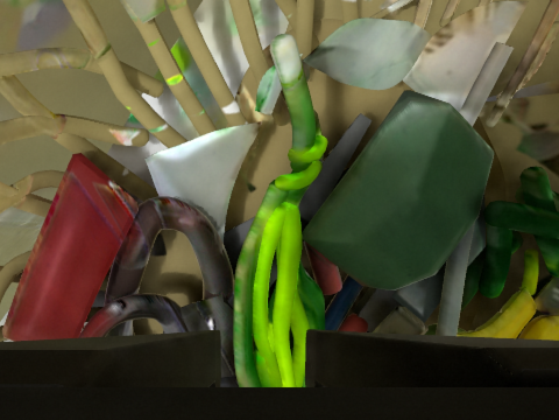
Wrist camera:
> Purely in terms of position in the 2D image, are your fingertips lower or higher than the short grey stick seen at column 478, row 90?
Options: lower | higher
lower
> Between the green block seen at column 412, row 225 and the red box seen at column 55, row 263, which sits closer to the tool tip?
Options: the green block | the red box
the green block
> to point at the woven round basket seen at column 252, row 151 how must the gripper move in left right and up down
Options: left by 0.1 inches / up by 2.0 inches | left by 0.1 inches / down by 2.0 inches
left by 0.1 inches / up by 2.0 inches
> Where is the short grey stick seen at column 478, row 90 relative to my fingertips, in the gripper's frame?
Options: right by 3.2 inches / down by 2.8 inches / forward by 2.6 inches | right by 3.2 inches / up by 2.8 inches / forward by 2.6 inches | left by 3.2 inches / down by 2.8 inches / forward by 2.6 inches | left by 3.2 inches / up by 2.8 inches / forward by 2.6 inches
right by 3.2 inches / up by 2.8 inches / forward by 2.6 inches
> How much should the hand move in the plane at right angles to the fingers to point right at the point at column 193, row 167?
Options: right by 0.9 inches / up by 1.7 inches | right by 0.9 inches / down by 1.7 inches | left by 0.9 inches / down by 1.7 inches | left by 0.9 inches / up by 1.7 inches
left by 0.9 inches / up by 1.7 inches
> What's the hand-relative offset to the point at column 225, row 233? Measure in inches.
Left by 0.5 inches / up by 0.6 inches / forward by 3.1 inches
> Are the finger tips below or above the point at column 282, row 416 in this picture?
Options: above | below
above
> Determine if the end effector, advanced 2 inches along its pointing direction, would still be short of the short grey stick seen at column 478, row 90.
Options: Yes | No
Yes
